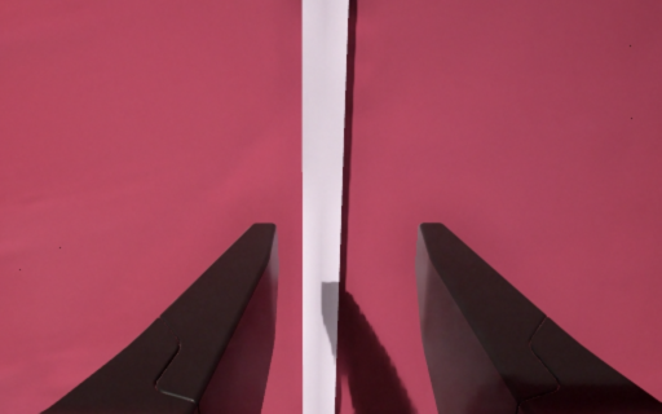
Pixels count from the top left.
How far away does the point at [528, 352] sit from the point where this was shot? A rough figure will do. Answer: 8 cm
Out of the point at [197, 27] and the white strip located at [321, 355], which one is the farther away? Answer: The white strip located at [321, 355]
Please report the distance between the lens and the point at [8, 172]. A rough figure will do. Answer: 14 cm
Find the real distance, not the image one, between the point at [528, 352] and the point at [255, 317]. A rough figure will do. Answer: 4 cm
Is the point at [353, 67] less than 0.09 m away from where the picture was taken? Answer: Nope
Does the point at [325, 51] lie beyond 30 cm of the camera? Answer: Nope
